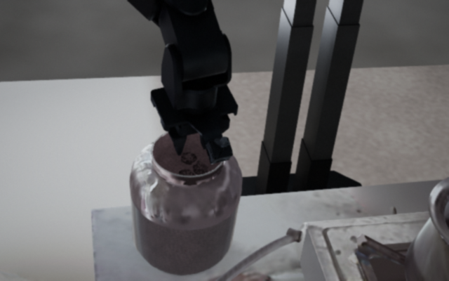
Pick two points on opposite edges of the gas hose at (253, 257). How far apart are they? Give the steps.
Physical span: about 12.7 cm
Endpoints: (219, 277), (301, 231)
Span in the image = sqrt((301 - 219)^2 + (277 - 231)^2) = 94 px
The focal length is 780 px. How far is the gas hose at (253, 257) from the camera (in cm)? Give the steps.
Distance = focal length * physical span / span in the image = 780 * 12.7 / 94 = 105.4 cm
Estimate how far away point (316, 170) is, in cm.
174.2
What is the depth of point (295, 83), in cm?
157.5
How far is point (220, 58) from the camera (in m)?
0.938
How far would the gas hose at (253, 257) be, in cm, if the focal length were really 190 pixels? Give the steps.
Distance = focal length * physical span / span in the image = 190 * 12.7 / 94 = 25.7 cm
